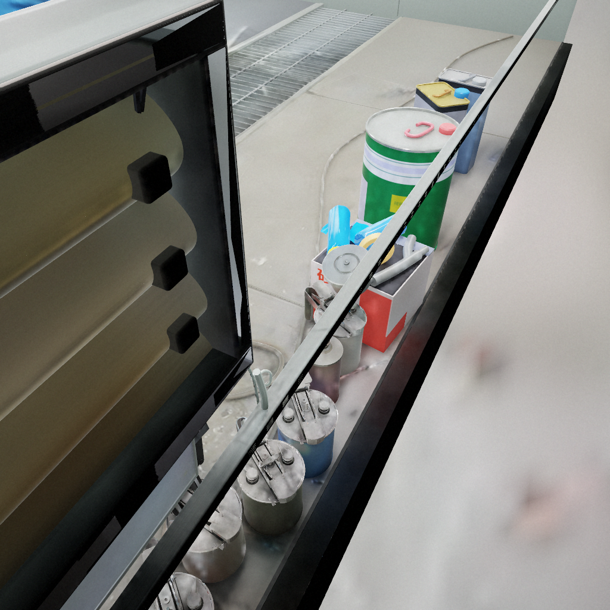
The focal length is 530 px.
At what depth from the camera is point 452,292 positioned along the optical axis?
4.715ft

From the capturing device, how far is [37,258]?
0.844ft

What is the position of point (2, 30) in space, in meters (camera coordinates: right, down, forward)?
(-0.130, -0.118, 0.227)

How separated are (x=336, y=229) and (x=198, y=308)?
0.844 m

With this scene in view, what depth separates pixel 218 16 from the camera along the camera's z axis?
27.8cm

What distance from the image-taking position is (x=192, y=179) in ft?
1.115

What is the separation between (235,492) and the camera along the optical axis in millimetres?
827

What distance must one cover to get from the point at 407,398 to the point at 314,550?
1.643ft

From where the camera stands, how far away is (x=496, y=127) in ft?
7.003

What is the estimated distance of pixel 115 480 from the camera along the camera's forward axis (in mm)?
366

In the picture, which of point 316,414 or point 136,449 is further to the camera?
point 316,414

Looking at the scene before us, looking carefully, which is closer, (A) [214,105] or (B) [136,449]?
(A) [214,105]

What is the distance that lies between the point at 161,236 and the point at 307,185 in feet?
4.909

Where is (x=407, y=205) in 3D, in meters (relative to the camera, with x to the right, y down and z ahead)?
(0.169, -0.165, 0.877)

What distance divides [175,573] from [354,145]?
64.22 inches

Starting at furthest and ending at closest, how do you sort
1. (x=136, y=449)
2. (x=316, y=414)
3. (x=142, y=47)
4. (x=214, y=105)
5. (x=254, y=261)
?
(x=254, y=261)
(x=316, y=414)
(x=136, y=449)
(x=214, y=105)
(x=142, y=47)

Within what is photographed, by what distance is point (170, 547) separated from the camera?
0.473 meters
